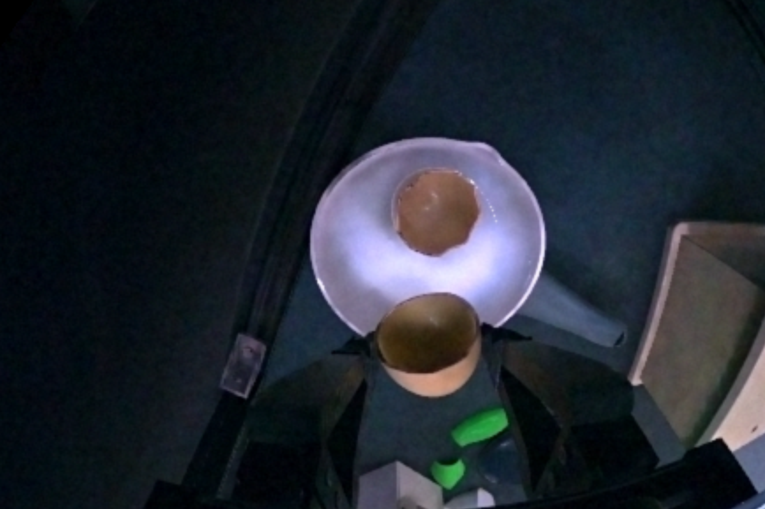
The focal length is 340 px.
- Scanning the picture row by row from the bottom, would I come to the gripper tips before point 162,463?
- No.
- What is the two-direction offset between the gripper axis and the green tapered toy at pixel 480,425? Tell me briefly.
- Just 49 mm right and 131 mm down.
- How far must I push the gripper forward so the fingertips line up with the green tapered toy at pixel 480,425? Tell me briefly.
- About 53 mm.
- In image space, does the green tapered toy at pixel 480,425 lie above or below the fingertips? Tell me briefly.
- The green tapered toy at pixel 480,425 appears below the fingertips in the photo.
